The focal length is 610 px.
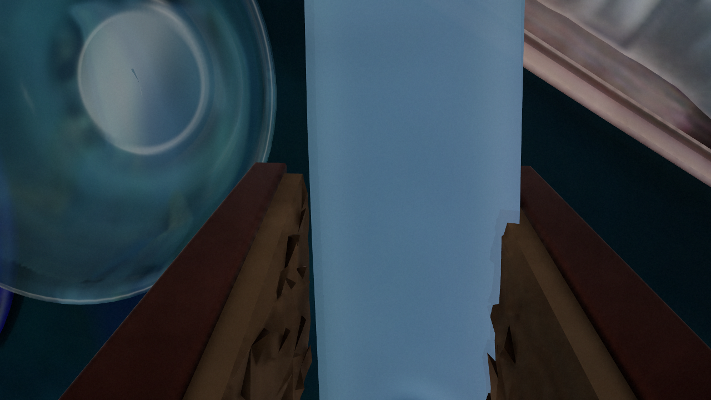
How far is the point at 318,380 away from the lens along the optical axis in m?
0.234

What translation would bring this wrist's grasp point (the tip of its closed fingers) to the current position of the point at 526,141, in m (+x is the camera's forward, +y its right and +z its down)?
(0.133, 0.053, -0.027)

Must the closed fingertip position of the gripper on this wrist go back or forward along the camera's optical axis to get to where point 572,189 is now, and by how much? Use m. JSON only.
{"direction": "forward", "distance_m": 0.135}

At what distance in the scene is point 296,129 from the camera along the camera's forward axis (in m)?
0.212

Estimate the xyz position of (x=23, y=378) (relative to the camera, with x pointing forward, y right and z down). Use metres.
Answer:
(0.253, -0.137, 0.074)

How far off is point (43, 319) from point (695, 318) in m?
0.244

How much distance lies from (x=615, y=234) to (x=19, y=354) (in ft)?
0.770

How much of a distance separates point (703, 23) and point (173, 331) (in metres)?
0.123

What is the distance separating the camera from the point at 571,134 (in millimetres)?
200

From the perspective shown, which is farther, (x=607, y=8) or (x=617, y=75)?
(x=617, y=75)

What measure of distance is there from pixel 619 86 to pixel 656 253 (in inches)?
2.29

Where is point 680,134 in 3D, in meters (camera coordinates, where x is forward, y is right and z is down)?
(0.127, 0.067, -0.014)

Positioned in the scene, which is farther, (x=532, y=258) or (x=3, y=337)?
(x=3, y=337)

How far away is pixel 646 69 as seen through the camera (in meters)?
0.189

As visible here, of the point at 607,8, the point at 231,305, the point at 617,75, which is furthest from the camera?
the point at 617,75

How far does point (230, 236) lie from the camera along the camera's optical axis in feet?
0.157

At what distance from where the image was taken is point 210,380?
0.032m

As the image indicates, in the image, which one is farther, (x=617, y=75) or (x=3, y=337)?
(x=3, y=337)

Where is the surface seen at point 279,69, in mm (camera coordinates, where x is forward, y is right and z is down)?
(207, -26, -44)

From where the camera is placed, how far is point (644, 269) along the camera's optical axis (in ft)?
0.680

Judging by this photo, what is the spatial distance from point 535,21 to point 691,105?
5.5 centimetres

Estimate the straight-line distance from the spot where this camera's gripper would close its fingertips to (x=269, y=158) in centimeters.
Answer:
15.2

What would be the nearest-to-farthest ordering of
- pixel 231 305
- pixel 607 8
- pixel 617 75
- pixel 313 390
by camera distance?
pixel 231 305, pixel 607 8, pixel 617 75, pixel 313 390

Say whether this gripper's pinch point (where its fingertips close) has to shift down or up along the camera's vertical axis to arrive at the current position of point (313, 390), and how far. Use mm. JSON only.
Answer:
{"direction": "down", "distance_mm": 66}

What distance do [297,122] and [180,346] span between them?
0.593 feet

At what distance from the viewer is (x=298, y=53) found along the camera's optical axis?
0.673 ft

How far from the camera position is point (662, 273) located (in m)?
0.207
